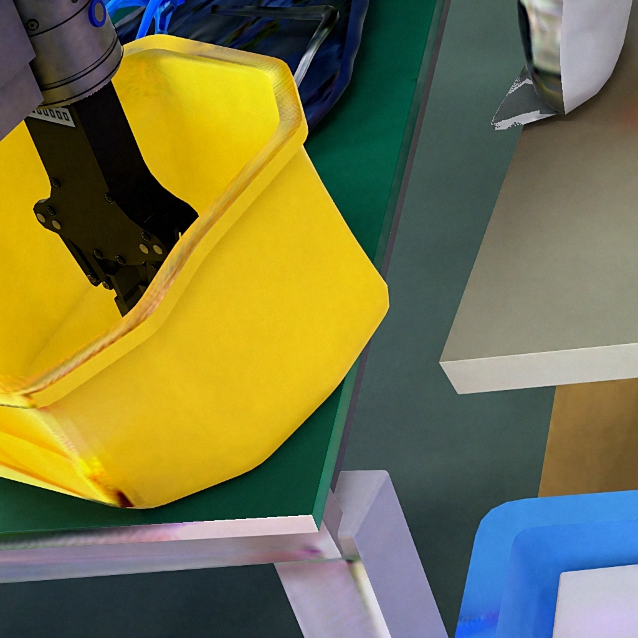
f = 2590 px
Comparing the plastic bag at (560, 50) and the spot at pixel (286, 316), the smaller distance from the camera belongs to the spot at pixel (286, 316).
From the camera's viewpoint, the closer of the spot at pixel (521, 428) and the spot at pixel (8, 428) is the spot at pixel (8, 428).
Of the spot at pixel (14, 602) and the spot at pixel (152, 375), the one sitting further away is the spot at pixel (14, 602).
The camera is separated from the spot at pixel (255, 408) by 1.24 m.
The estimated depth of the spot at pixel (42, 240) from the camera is 1.36 m.
